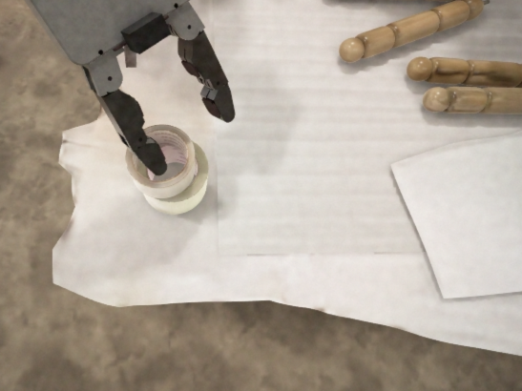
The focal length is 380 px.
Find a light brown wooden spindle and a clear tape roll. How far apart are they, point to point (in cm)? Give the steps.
Light brown wooden spindle: at (382, 38), depth ≈ 69.4 cm
Clear tape roll: at (156, 131), depth ≈ 51.3 cm
Difference across the image ≈ 42.8 cm
Depth difference = 69.4 - 51.3 = 18.1 cm
Straight-line distance = √(difference across the image² + depth difference²) = √(42.8² + 18.1²) = 46.5 cm
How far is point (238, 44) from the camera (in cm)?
72.3
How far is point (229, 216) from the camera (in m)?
0.601
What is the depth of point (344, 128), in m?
0.674
